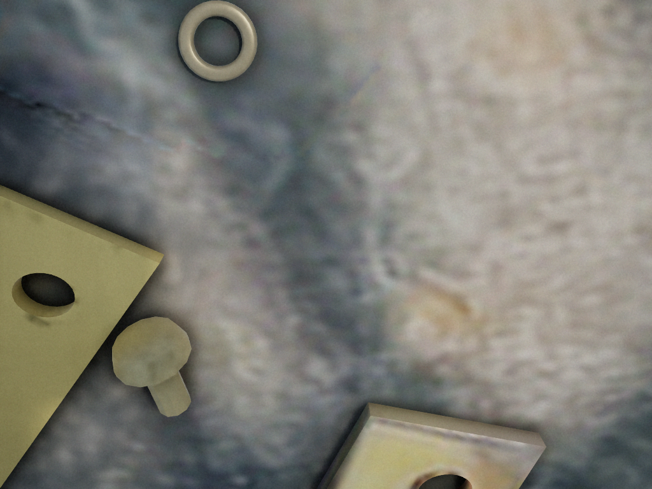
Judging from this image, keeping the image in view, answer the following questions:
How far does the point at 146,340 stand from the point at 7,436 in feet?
0.090

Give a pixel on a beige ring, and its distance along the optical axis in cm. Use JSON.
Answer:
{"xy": [186, 31], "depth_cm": 9.3}

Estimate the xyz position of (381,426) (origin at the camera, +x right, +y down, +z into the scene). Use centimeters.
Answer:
(0.8, 2.7, 10.9)

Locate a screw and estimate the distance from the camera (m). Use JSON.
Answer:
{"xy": [138, 354], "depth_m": 0.098}

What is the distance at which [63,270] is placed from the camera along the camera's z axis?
100 millimetres

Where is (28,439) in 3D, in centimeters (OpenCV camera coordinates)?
(-4.3, 2.8, 10.8)

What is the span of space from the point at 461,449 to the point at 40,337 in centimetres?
6.2

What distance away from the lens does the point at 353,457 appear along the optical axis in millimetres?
111

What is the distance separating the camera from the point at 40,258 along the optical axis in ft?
0.325

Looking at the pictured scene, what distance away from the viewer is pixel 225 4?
9.2 centimetres

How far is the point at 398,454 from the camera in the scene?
0.111 metres

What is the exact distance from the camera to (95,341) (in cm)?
10.3

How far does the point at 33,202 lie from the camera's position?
99 millimetres

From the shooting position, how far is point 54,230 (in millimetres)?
98

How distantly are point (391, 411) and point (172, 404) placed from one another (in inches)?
1.25
